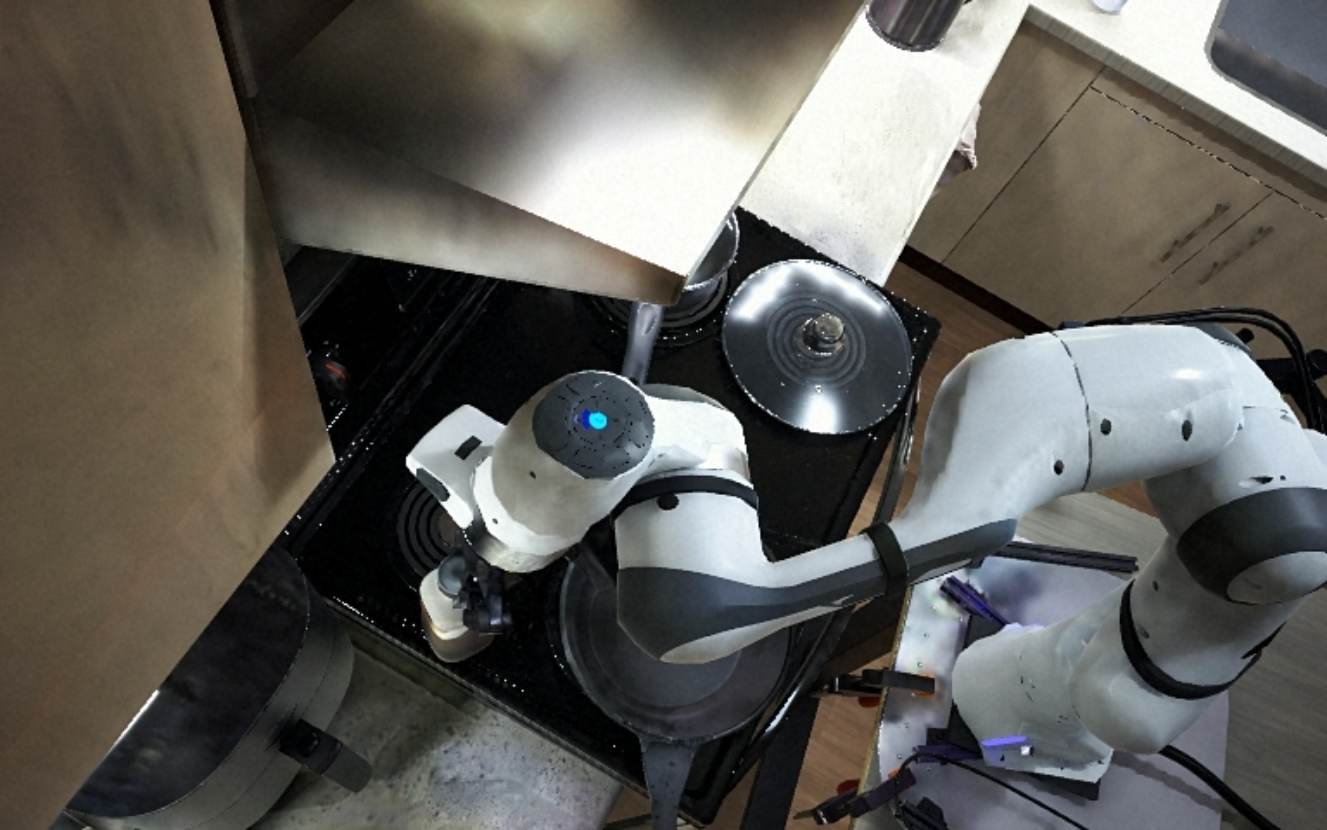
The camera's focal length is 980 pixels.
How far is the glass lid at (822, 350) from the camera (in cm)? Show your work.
Real span ≈ 26.6 cm
Endpoints: (727, 303), (905, 392)
Span in pixels = √((905 − 727)² + (392 − 303)²) = 199 px
Distance = focal length × real span / span in pixels = 980 × 26.6 / 199 = 131.0 cm
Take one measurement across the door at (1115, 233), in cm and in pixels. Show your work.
Real span ≈ 41.6 cm
Endpoints: (1026, 159), (1167, 276)
Span in pixels = √((1167 − 1026)² + (276 − 159)²) = 183 px
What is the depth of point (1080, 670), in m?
0.921
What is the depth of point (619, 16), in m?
0.401
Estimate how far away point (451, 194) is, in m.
0.356
